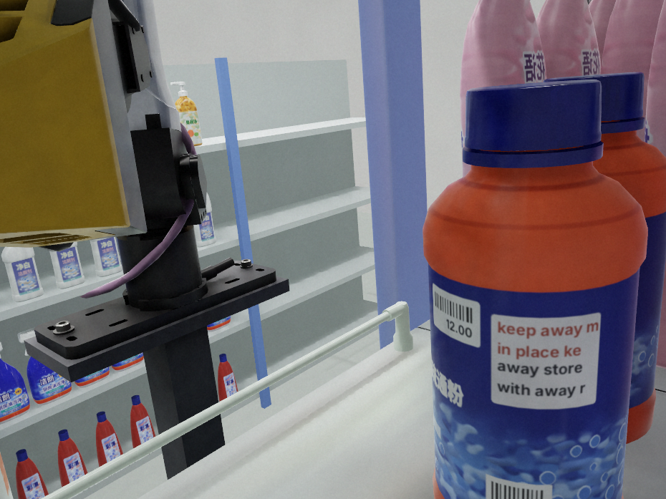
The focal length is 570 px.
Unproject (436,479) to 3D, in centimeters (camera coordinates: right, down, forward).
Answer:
(4.0, 8.9, 21.9)

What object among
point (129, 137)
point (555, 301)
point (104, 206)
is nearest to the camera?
point (104, 206)

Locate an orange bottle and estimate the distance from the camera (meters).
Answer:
(556, 301), 0.162 meters

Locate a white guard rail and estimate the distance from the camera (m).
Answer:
(59,496), 0.217 m

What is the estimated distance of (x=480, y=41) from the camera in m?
0.345

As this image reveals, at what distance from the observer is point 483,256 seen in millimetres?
165

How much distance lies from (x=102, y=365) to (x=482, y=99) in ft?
1.142

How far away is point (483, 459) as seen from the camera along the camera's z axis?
0.186 m

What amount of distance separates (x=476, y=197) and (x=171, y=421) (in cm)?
41.4

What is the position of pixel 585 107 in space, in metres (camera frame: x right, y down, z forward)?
(0.073, -0.041, 0.162)

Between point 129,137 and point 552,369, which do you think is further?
point 552,369

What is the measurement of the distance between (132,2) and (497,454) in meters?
0.379

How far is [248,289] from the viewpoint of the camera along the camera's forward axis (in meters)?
0.512

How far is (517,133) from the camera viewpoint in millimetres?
164

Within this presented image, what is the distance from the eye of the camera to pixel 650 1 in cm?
36.7

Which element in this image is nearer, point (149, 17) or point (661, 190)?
point (661, 190)

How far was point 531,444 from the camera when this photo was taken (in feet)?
0.578

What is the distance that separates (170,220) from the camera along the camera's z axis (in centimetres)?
45.5
